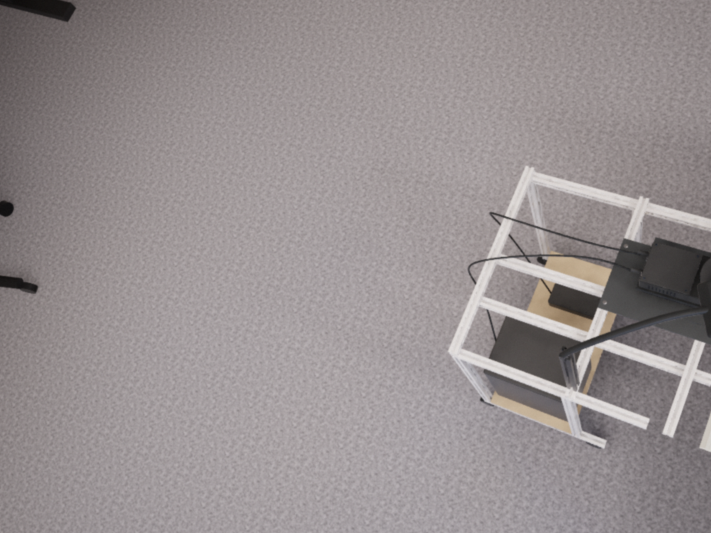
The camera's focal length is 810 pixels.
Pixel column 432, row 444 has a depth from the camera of 2.3 meters.
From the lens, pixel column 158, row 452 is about 2.5 meters away.
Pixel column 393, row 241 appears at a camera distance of 2.5 meters.
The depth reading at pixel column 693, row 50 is 2.5 meters.
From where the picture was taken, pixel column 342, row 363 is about 2.4 meters away.
